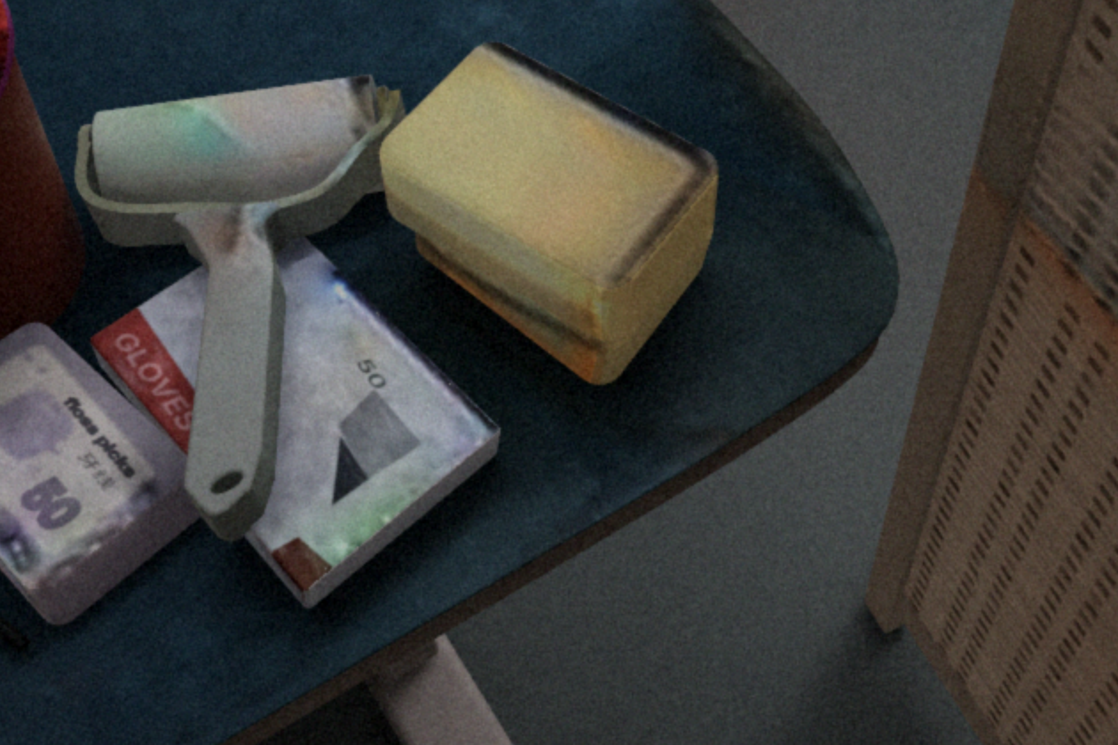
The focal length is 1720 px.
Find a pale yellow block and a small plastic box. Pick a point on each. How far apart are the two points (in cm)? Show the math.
Pale yellow block: pixel (637, 217), depth ≈ 58.5 cm
Small plastic box: pixel (89, 478), depth ≈ 58.0 cm
Difference across the image ≈ 20.5 cm
Depth difference = 58.5 − 58.0 = 0.5 cm
Distance = √(difference across the image² + depth difference²) = √(20.5² + 0.5²) = 20.5 cm
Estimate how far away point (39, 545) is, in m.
0.568
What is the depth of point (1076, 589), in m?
0.994
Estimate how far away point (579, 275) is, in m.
0.576
